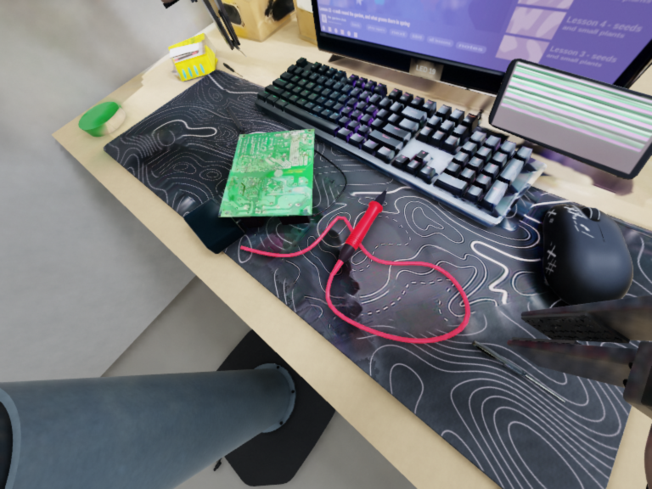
**Question:** Need the farther of the keyboard located at column 357, row 103 and the yellow carton located at column 199, row 47 from the camera.
A) the yellow carton B) the keyboard
**Answer:** A

**Question:** Tell me which of the spot at column 86, row 119 and the black mouse located at column 570, row 263 is more distant from the lens.
A) the black mouse located at column 570, row 263 B) the spot at column 86, row 119
**Answer:** B

**Question:** Compute the depth of the spot at column 248, row 199 in camera coordinates.
A) 11.8 in B) 6.3 in C) 3.4 in
**Answer:** A

**Question:** Less than 23 in from the camera: is that where the phone located at column 605, row 142 is?
A) No B) Yes
**Answer:** B

**Question:** Camera-to-black rectangular block located at column 203, row 216 range?
A) 13.1 in B) 53.3 in C) 107.6 in D) 26.4 in
**Answer:** A

